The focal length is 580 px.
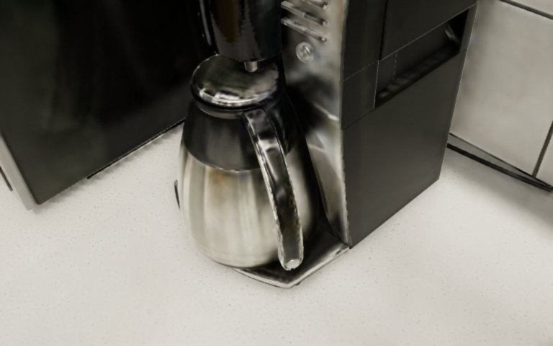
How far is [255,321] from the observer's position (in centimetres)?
57.7

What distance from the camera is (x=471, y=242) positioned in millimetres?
634

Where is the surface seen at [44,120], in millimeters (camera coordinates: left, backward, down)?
(248, -615, -56)

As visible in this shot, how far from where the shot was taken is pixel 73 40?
0.592 metres

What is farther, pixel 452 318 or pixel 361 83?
pixel 452 318

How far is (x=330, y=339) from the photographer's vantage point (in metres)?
0.559

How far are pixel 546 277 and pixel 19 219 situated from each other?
594 millimetres

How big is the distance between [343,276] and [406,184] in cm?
12.5

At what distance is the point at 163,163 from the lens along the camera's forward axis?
74.3 centimetres

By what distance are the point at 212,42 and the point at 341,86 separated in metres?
0.119

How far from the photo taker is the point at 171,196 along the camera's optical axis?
702mm

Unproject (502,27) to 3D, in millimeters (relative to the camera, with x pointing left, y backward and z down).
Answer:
(-242, -618, -156)

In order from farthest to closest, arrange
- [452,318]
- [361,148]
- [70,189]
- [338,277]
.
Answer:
[70,189] → [338,277] → [452,318] → [361,148]

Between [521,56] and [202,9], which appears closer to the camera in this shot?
[202,9]

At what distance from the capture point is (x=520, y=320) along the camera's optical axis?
0.565 m

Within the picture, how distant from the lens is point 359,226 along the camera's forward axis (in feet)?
2.017

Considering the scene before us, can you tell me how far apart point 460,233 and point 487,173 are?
0.107 metres
